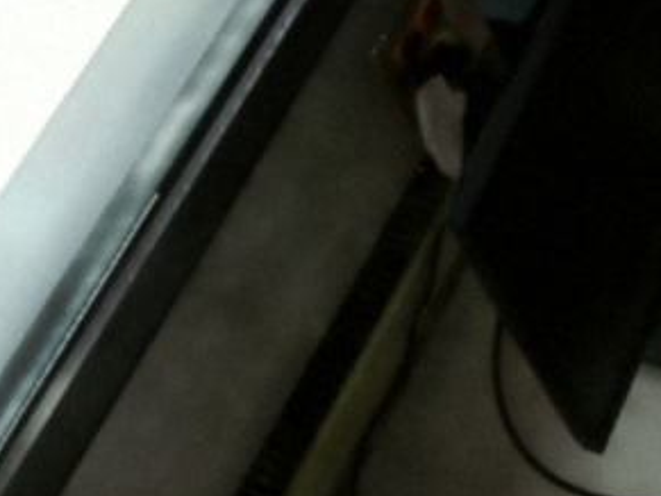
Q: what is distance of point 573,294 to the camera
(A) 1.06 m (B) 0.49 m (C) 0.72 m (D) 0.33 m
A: A
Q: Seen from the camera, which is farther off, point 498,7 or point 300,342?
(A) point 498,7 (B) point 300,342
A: B
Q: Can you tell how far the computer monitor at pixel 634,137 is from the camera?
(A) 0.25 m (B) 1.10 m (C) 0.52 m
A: B
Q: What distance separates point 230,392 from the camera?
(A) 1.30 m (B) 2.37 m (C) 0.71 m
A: A
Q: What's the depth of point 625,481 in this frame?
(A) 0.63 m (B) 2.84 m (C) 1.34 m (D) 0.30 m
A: C
